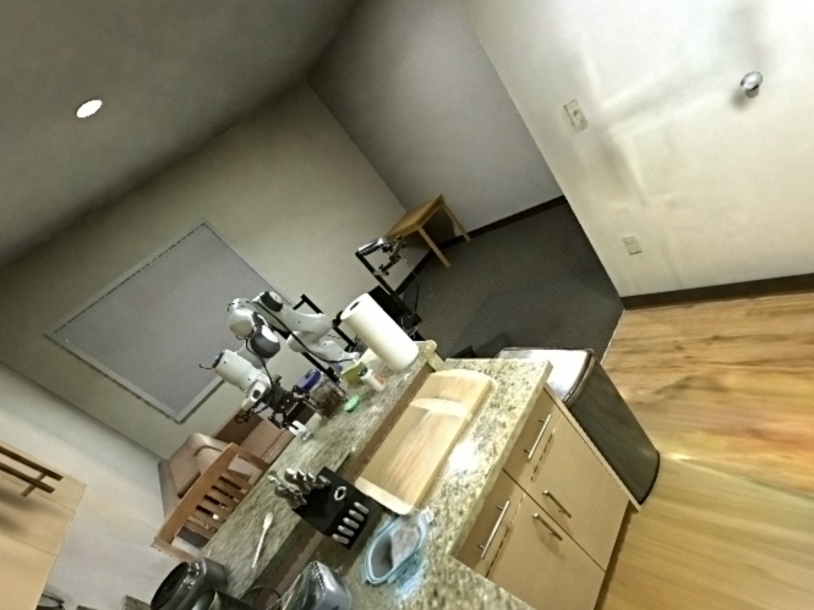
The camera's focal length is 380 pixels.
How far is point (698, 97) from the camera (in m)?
1.436
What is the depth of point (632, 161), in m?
1.733
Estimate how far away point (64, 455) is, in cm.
208.8
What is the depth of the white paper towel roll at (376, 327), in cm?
136.6
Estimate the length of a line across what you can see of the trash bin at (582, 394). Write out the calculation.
True span: about 71.3 cm
Opposite edges: (536, 347), (658, 470)
Span in pixels = sqrt((658 - 536)^2 + (470 - 347)^2) = 173 px
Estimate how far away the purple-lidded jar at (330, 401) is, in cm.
144.0
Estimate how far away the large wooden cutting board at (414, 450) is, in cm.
116.9
